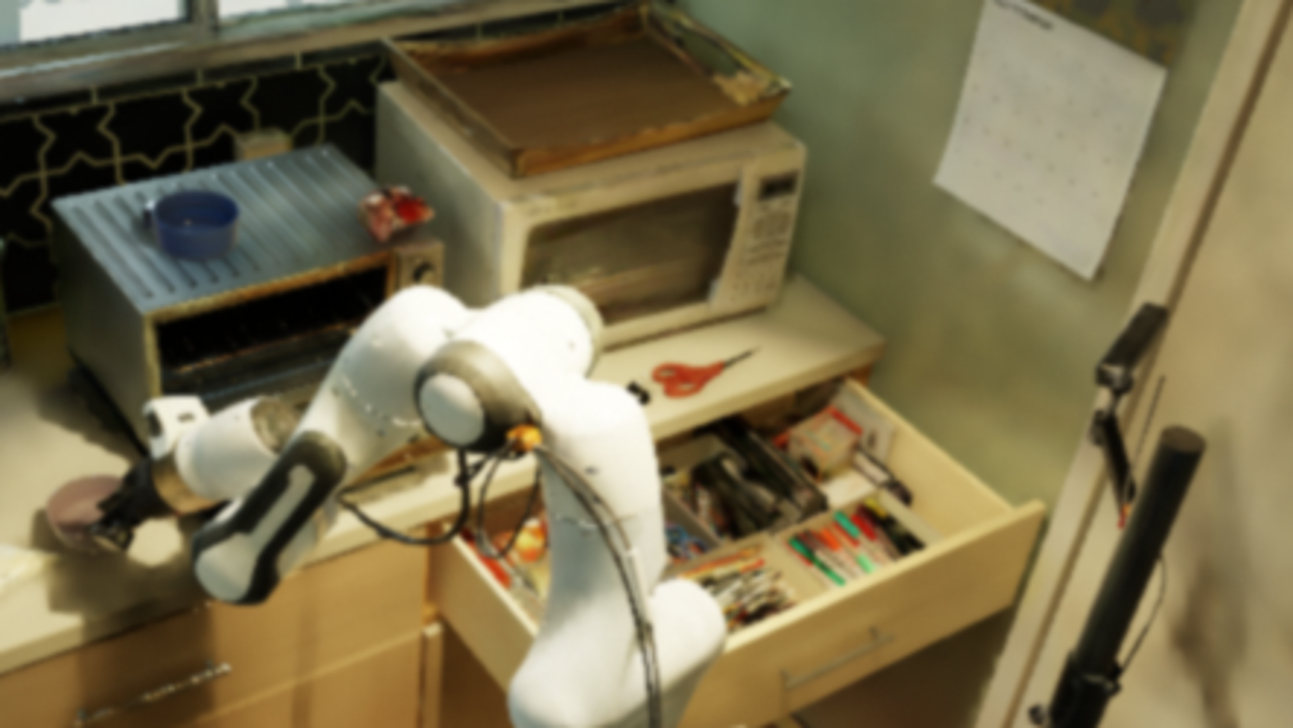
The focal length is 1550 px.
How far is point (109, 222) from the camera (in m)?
2.020
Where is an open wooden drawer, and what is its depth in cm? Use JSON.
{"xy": [907, 589], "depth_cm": 215.6}
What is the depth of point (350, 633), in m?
2.108
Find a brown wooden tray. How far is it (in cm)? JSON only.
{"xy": [563, 112], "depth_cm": 230.5}
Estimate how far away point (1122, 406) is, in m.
2.108
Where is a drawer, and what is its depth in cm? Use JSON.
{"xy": [77, 723], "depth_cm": 186.5}
